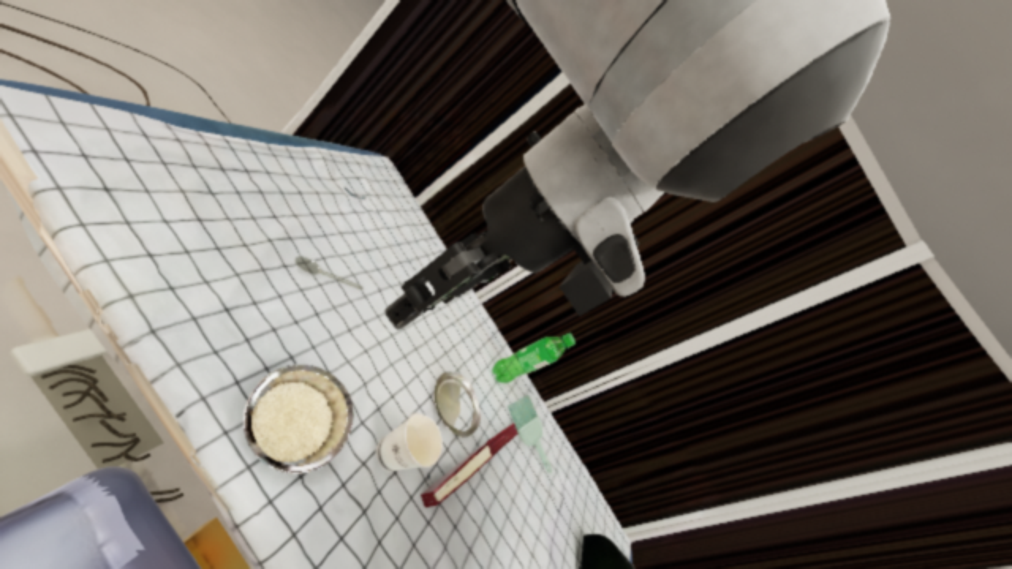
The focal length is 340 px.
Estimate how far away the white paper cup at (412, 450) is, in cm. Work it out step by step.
Physical size ≈ 7.3 cm
Opposite edges: (395, 428), (426, 467)
Size in the image = √((426 - 395)² + (467 - 428)²) = 50 px
Distance = focal length · physical size / size in the image = 340 · 7.3 / 50 = 49.6 cm
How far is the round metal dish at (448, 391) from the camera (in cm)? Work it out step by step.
Physical size ≈ 13.6 cm
Opposite edges: (442, 374), (472, 434)
Size in the image = √((472 - 442)² + (434 - 374)²) = 67 px
Distance = focal length · physical size / size in the image = 340 · 13.6 / 67 = 69.0 cm
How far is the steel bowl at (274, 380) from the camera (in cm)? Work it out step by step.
Physical size ≈ 13.1 cm
Opposite edges: (250, 395), (346, 442)
Size in the image = √((346 - 250)² + (442 - 395)²) = 107 px
Distance = focal length · physical size / size in the image = 340 · 13.1 / 107 = 41.6 cm
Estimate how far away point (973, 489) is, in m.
0.864
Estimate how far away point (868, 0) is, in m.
0.103
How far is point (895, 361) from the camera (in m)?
0.899
